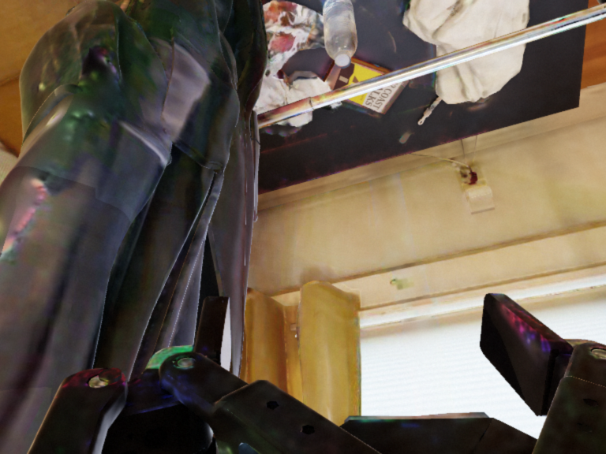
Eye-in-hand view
Input: Estimate the distance between the camera and pixel 180,173.
Output: 19.2 in
Input: Under 10 in from the camera, pixel 55,72? Answer yes or no.
Output: no
Input: From where the camera stands, is pixel 188,405 or the water bottle seen at 345,39 closer?
Output: pixel 188,405
Input: Camera-wise, pixel 222,193 or pixel 14,185, which is closer?
Output: pixel 14,185
Input: How far does the camera sit from pixel 110,226?
Output: 14.5 in
Input: Pixel 342,426 — depth?
Output: 3.7 in
Input: How far does the water bottle seen at 345,39 sit from pixel 180,173?
Output: 20.9 in
